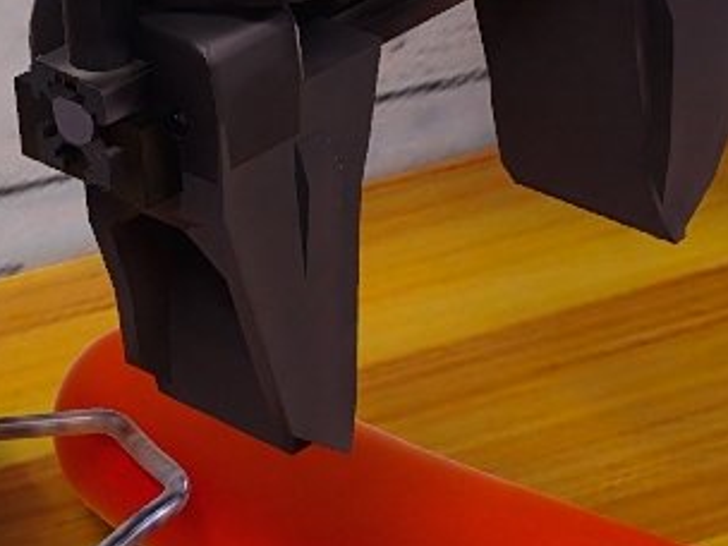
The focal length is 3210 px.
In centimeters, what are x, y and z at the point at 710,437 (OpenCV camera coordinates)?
(4.7, 2.2, 43.5)

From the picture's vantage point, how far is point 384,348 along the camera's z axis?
18.03 inches

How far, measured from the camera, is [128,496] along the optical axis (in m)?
0.399

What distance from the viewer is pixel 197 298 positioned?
32.9 cm

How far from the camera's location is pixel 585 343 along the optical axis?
0.457 m

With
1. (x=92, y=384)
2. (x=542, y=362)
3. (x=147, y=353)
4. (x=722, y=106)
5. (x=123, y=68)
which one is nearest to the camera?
(x=123, y=68)

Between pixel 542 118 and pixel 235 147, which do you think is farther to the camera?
pixel 542 118

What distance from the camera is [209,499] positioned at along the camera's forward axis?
389 mm

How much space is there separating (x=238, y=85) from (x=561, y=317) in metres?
0.171

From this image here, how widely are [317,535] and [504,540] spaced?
0.079ft

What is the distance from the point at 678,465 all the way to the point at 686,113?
3.35 inches

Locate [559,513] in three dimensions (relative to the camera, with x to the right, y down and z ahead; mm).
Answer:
(23, 28, 371)

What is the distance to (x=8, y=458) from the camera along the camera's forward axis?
0.437m

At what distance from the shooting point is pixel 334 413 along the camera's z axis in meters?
0.326

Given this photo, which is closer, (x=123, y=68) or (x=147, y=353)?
(x=123, y=68)

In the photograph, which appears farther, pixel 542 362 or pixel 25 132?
pixel 542 362

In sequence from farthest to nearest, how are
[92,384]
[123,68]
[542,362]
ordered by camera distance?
[542,362]
[92,384]
[123,68]

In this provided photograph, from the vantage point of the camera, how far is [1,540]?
1.379 feet

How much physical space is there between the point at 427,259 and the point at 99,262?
49 mm

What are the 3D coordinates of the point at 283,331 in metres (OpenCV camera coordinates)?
(-0.008, 0.006, 0.316)

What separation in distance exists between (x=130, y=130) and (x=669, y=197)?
8.3 centimetres

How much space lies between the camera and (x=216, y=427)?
392 mm

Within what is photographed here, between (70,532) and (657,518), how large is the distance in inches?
3.03
